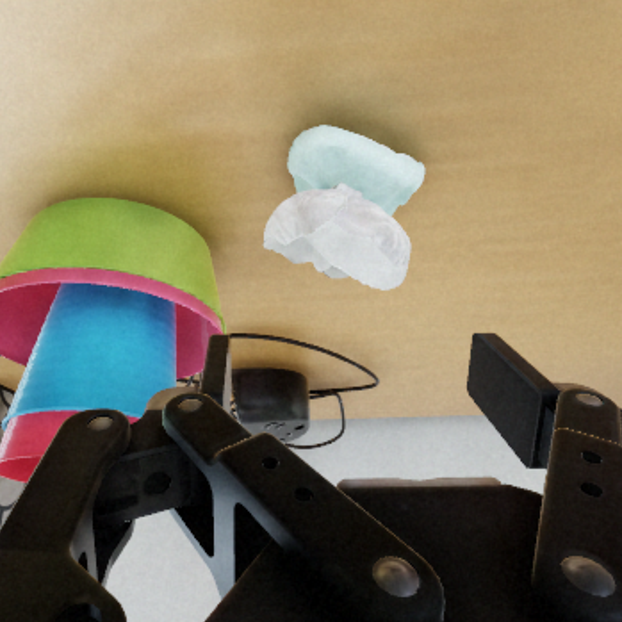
Pixel x=186, y=79 lies at roughly 6.5 in from the camera.
From where the picture was taken, the black cable near x=316, y=392 is about 18.4 in away.
In this image, the depth of the green bowl near x=139, y=237 is roughly 8.3 in.
The distance between the lens and pixel x=90, y=268 is 7.5 in.
Relative to the camera, pixel x=57, y=268 sits at a depth of 7.5 in.
